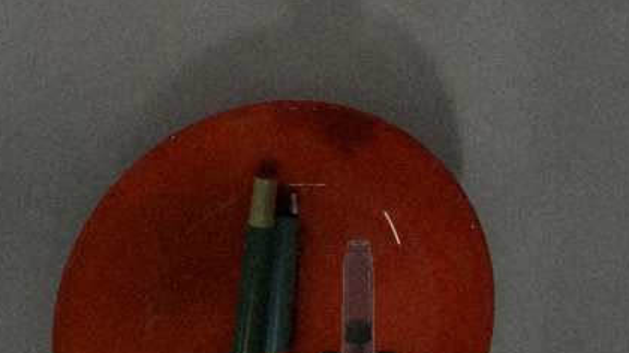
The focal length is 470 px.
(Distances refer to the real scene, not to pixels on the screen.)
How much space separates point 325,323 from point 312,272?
22mm

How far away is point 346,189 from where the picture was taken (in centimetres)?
21.0

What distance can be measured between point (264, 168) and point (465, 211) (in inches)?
3.29

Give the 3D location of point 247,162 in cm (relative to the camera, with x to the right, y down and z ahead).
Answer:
(-2.6, -0.7, 20.1)

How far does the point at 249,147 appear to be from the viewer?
0.636ft

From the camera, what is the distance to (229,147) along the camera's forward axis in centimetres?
19.0

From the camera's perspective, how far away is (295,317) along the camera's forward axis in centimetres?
21.4

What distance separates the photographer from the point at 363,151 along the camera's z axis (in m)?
0.193

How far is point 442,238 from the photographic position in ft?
0.642

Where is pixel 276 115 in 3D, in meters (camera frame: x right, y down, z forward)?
(-0.013, -0.023, 0.177)

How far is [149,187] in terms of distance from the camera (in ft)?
0.607

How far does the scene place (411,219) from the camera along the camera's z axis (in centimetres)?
20.4
